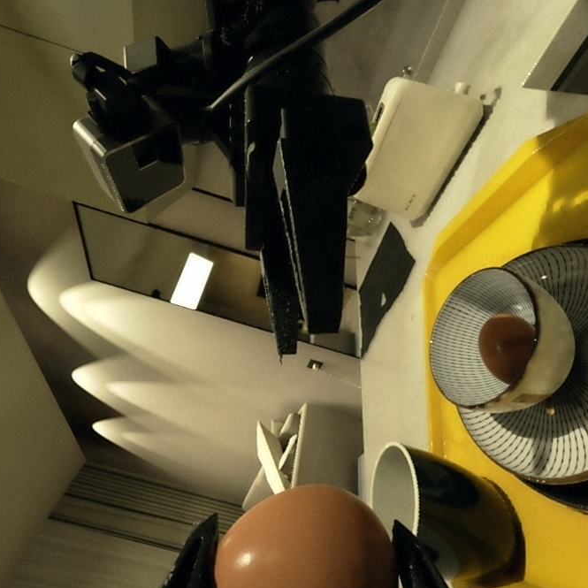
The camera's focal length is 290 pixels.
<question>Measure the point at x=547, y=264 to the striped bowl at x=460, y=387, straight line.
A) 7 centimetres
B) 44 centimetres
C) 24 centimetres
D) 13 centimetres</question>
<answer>D) 13 centimetres</answer>
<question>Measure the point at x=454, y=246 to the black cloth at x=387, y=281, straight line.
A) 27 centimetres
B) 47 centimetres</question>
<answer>A) 27 centimetres</answer>
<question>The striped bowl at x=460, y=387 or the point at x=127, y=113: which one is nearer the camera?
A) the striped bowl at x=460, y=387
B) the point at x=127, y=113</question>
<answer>B) the point at x=127, y=113</answer>
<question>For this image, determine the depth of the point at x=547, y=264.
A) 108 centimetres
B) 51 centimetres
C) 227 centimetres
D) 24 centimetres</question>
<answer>D) 24 centimetres</answer>
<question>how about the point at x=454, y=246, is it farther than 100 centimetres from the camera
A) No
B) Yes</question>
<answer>A) No</answer>
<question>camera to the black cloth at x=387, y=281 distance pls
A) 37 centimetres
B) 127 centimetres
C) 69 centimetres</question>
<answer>C) 69 centimetres</answer>
